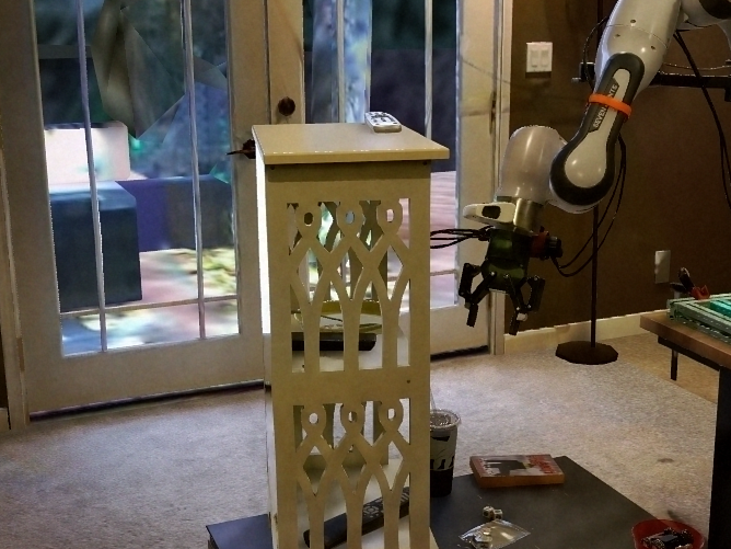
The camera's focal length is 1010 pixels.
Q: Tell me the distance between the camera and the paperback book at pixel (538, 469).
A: 7ft
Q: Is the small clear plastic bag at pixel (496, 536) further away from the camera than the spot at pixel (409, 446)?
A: yes
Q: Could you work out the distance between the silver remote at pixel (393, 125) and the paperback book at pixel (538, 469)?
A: 3ft
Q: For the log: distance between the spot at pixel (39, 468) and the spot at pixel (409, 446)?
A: 6ft
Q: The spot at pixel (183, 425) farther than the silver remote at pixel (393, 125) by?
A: 6ft
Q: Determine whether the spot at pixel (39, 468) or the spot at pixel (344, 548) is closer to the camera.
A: the spot at pixel (344, 548)
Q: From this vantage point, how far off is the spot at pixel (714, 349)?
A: 6ft
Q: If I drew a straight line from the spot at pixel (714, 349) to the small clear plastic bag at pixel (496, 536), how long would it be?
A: 2ft
